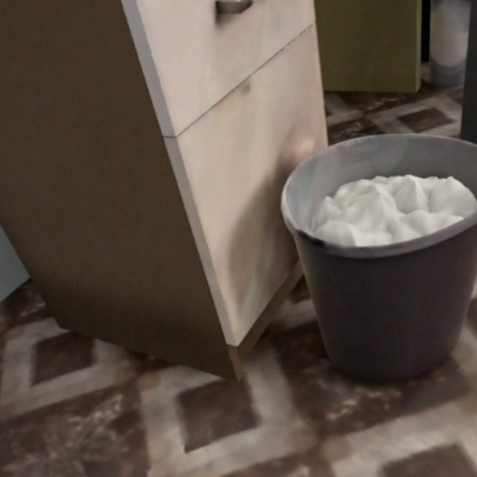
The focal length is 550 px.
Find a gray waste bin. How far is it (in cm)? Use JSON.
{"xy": [368, 225], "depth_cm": 60.5}
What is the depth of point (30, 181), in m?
0.63
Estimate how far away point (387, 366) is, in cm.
64.5
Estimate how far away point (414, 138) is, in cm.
64.9
